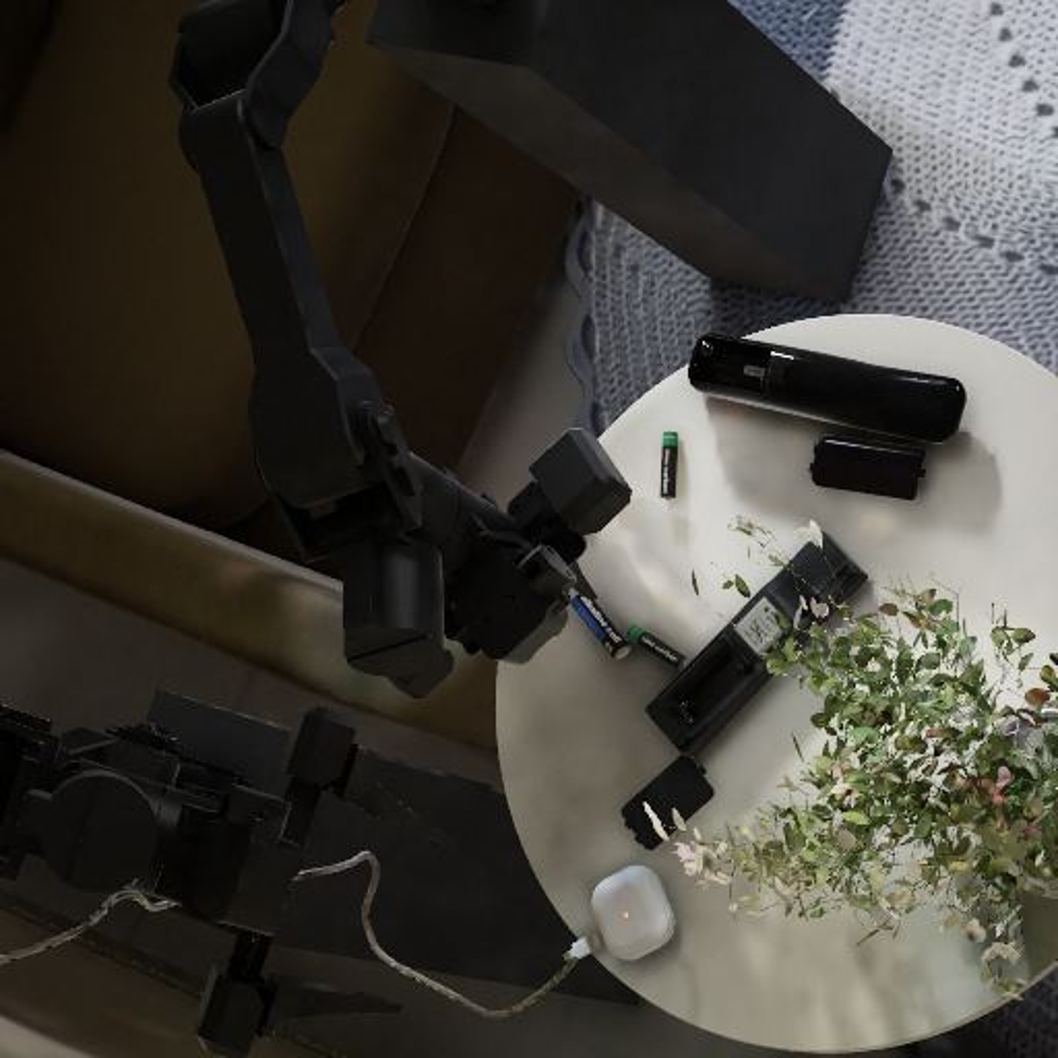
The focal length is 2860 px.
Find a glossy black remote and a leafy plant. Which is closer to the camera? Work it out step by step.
Glossy black remote: pixel (794, 387), depth: about 176.1 cm
Leafy plant: pixel (881, 786), depth: about 151.7 cm
Depths: 151.7 < 176.1
Closer to the camera: leafy plant
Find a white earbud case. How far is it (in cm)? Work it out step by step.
Pixel: (645, 904)
Edges: (617, 872), (649, 952)
Size in the image = sqrt((649 - 617)^2 + (952 - 872)^2) = 86 px
Real size: about 5.3 cm
Depth = focal length * real size / size in the image = 2860 * 5.3 / 86 = 176.3 cm
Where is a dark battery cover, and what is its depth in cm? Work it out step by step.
Pixel: (870, 468)
Edges: (863, 493), (871, 440)
Size in the image = sqrt((871 - 863)^2 + (493 - 440)^2) = 54 px
Real size: about 3.3 cm
Depth = focal length * real size / size in the image = 2860 * 3.3 / 54 = 174.8 cm
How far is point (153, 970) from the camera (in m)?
2.569
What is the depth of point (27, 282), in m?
2.417
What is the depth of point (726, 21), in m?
2.164
